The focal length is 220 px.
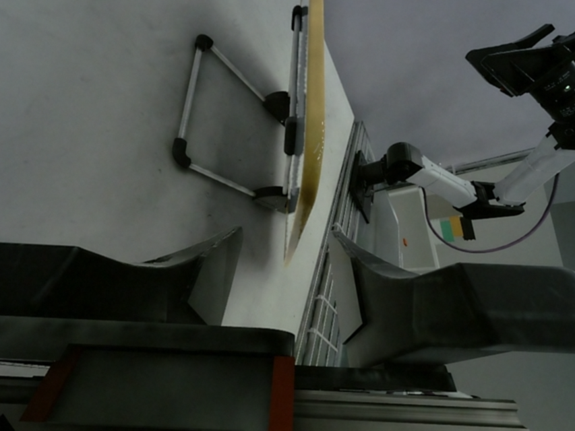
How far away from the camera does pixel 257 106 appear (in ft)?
1.000

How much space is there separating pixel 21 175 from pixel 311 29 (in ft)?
0.530

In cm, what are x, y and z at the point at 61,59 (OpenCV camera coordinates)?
(-14.3, -9.8, 14.1)

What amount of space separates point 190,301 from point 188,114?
0.181 metres

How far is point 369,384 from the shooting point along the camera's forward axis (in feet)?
0.221

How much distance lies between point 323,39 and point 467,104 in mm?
864

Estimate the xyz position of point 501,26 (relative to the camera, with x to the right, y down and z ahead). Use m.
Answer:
(0.540, -0.476, 0.557)

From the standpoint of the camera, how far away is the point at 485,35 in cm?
57.6

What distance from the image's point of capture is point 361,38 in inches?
25.88

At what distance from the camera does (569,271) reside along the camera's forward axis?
0.123 ft

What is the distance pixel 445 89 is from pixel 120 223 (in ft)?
2.910

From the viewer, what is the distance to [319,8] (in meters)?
0.085

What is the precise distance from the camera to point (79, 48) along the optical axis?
0.151 meters

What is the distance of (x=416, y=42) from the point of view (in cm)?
62.5

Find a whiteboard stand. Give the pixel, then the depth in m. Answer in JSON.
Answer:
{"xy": [278, 108], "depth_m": 0.317}

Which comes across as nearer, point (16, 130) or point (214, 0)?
point (16, 130)

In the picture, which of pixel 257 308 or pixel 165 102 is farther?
pixel 257 308

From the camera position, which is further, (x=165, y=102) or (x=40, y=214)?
(x=165, y=102)
